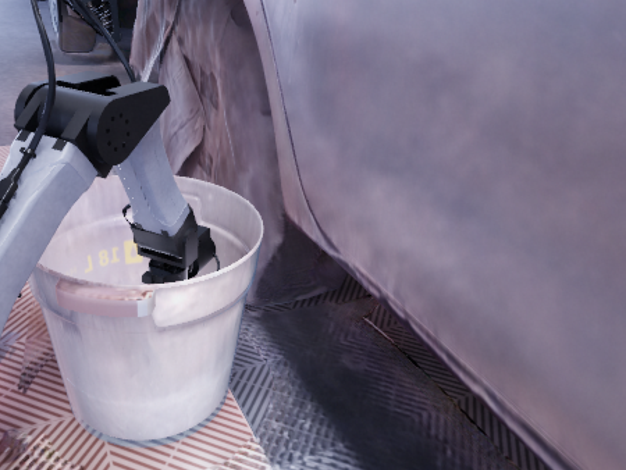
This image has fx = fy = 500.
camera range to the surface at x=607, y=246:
0.365 metres
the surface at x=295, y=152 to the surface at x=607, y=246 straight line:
0.444 metres
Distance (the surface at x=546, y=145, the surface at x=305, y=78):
0.360 metres
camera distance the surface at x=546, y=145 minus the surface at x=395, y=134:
-0.148 metres
